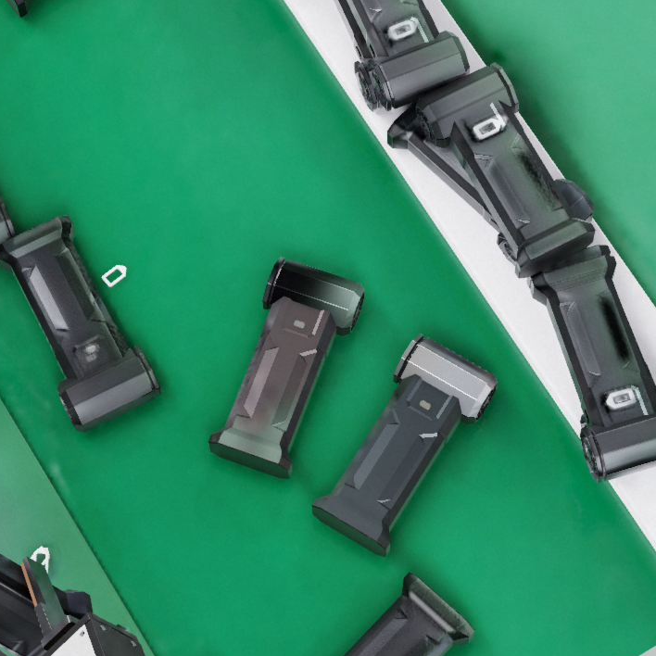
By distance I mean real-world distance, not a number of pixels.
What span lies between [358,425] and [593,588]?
0.21m

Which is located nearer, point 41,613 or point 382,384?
point 41,613

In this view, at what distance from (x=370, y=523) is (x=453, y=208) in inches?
10.30

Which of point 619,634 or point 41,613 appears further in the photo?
point 619,634

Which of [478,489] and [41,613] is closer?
[41,613]

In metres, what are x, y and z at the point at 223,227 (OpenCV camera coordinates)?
(-0.079, -0.076, 1.999)

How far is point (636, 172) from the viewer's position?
201.2 cm

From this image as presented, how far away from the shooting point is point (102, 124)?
203.0cm

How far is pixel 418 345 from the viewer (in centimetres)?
192.7

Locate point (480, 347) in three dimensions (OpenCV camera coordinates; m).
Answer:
(0.113, 0.015, 1.964)

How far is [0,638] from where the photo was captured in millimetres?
1683

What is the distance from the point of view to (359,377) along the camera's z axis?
6.421 feet

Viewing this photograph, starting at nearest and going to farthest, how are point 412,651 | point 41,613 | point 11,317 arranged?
point 41,613, point 412,651, point 11,317

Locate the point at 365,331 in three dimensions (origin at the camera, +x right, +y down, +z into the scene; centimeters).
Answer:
(2.8, 0.2, 197.0)

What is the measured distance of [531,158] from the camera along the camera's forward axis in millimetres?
1929

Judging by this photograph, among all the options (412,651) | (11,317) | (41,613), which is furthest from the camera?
(11,317)

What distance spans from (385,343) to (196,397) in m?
0.15

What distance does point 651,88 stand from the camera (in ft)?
6.68

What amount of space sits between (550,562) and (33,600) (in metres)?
0.43

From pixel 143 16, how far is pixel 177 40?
0.04 m

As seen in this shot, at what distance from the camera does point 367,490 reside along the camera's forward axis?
6.207 ft

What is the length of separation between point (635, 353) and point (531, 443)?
0.372ft

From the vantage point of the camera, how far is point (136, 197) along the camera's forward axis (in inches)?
79.07
